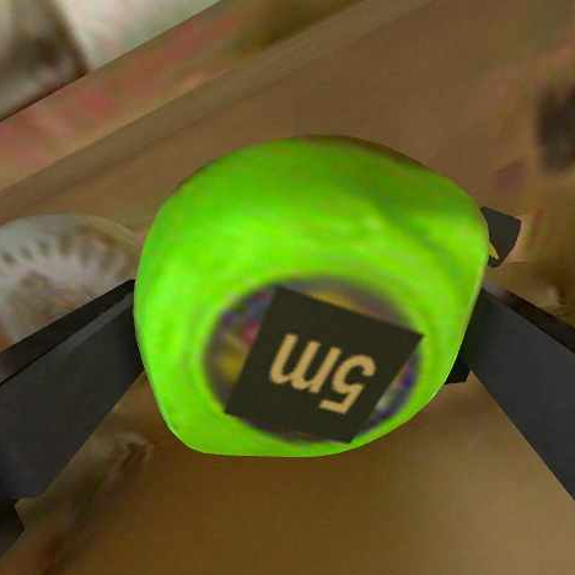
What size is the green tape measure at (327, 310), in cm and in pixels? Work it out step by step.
Real size ≈ 6.1 cm
Opposite edges: (143, 244), (461, 359)
Apparent size = sqrt((461 - 143)^2 + (359 - 244)^2) = 338 px
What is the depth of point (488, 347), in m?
0.06
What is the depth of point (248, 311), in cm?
5.6
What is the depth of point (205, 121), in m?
0.07
